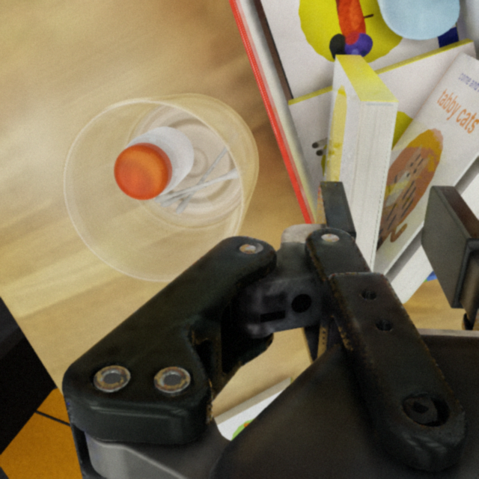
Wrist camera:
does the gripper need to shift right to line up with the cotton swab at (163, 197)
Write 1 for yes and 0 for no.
0
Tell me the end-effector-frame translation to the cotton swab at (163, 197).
left: 106 mm; down: 63 mm; forward: 143 mm
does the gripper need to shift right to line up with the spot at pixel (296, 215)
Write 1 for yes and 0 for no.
0
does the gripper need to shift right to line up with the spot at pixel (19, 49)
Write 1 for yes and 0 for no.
0
